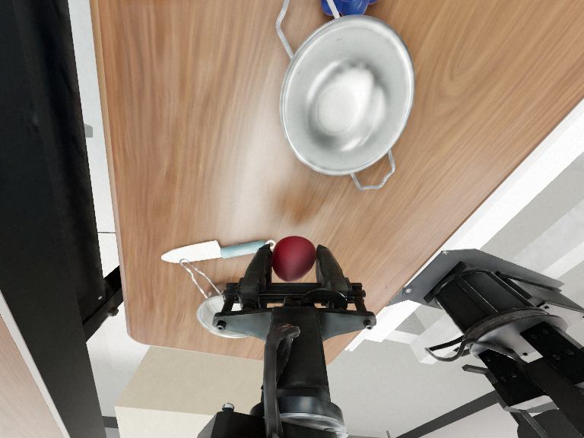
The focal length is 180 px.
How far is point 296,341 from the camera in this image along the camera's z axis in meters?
0.091

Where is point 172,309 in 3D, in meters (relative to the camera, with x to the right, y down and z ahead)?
(-0.190, 0.145, 0.287)

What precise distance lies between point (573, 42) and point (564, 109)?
52 millimetres

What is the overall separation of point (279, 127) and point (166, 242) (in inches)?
7.64

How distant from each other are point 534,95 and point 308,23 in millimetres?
205

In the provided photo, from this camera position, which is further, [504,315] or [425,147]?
[504,315]

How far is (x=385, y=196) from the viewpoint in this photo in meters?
0.201

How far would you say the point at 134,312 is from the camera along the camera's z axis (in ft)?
0.946

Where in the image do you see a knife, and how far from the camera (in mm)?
[198,254], 229 mm

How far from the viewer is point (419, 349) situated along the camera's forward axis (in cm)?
43.6

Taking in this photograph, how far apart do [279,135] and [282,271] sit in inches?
4.86

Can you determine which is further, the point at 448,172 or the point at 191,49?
the point at 448,172

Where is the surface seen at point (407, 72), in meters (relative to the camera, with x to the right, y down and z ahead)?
(0.080, -0.101, 0.125)

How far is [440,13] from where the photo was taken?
13.3 centimetres

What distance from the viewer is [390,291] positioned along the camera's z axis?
0.909 ft

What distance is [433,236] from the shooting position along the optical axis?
229 mm

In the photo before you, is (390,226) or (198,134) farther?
(390,226)

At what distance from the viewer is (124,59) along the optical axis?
141mm

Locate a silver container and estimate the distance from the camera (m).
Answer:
(330, 99), 0.156 m
